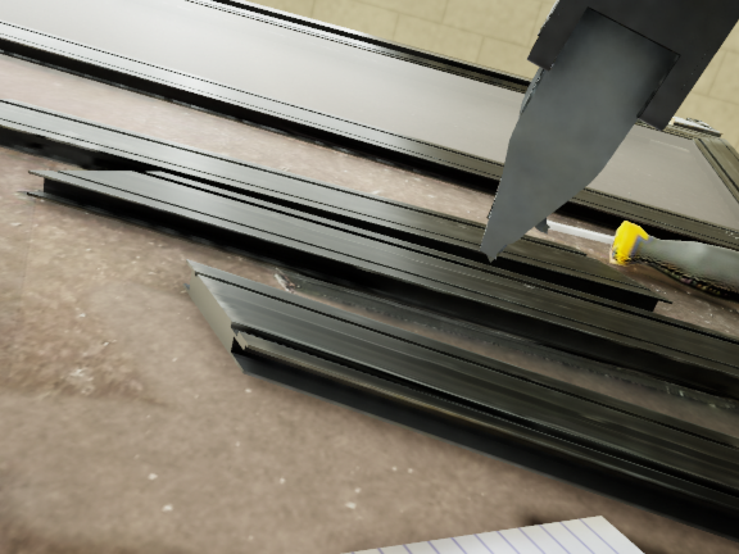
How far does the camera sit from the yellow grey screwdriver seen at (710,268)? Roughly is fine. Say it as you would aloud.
Forty-two centimetres.
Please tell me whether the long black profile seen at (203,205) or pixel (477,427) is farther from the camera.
The long black profile seen at (203,205).
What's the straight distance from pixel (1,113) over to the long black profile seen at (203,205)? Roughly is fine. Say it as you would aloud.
Fourteen centimetres.
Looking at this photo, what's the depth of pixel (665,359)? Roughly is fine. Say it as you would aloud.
Thirty-three centimetres.
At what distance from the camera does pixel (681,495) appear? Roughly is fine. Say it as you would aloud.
Twenty-four centimetres.
